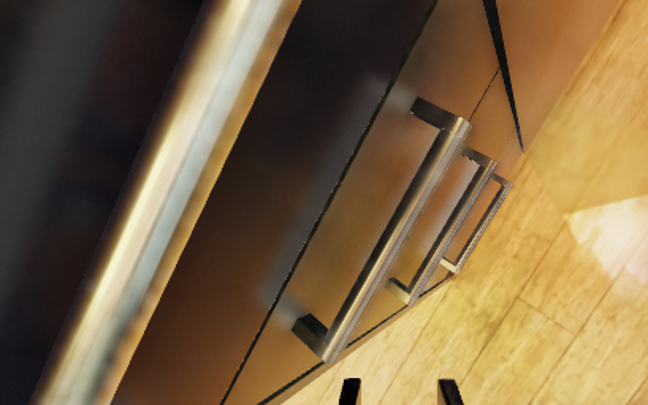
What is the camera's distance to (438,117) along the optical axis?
7.58 inches

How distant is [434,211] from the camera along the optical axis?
0.375m

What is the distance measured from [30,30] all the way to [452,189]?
1.207 ft

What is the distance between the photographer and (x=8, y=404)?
0.394 ft

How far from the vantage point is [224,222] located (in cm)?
14.3

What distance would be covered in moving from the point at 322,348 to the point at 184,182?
18.5 cm

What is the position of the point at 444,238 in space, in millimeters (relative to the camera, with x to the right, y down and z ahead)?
(123, 35, 342)

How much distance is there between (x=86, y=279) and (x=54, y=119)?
0.115 ft

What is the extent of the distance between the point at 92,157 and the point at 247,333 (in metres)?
0.137

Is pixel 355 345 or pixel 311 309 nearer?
pixel 311 309

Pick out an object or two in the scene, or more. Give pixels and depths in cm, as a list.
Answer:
- drawer (414, 152): 24.5 cm

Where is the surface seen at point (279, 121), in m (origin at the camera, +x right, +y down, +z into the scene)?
(-0.014, -0.030, 0.134)

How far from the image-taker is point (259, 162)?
13.9 cm

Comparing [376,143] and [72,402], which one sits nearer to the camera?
[72,402]

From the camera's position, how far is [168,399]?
0.183 m

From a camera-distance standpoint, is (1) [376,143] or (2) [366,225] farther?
(2) [366,225]

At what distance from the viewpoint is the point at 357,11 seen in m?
0.132

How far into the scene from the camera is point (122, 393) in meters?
0.155
